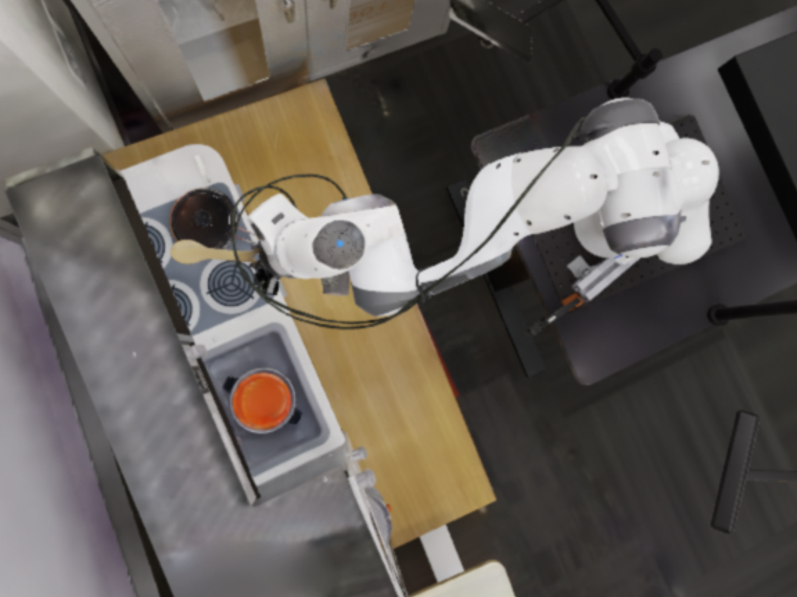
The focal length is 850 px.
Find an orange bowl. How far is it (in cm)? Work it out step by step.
Location: (251, 398)
Edges: (232, 401), (290, 401)
Span in pixels = 290 - 232 = 58 px
Physical span ~ 11.0 cm
Depth = focal length * physical span / span in pixels = 850 * 11.0 / 58 = 161.2 cm
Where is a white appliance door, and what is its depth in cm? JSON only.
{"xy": [361, 485], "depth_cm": 135.5}
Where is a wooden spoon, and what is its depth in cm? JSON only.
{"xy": [194, 254], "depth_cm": 145.1}
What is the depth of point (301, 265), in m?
1.20
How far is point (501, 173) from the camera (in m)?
1.14
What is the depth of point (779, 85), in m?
1.90
